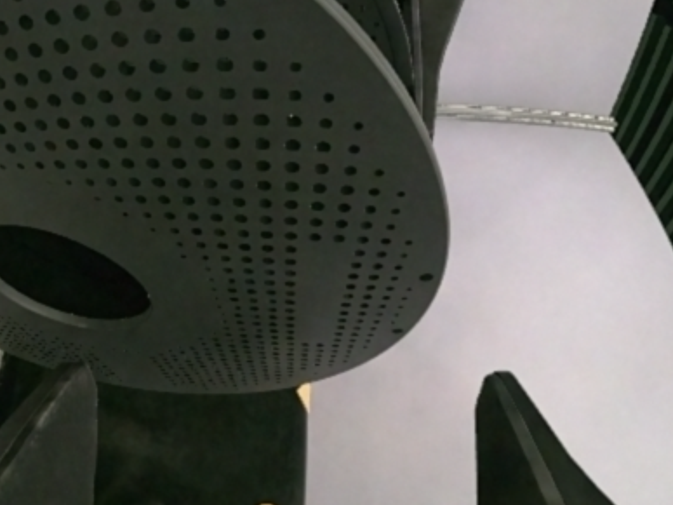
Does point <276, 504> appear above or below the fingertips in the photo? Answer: Below
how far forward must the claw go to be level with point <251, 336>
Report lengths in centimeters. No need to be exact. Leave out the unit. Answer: 4
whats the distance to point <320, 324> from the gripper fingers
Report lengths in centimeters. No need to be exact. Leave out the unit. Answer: 3
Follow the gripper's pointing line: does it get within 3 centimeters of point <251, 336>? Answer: Yep
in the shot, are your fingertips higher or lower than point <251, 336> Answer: Lower
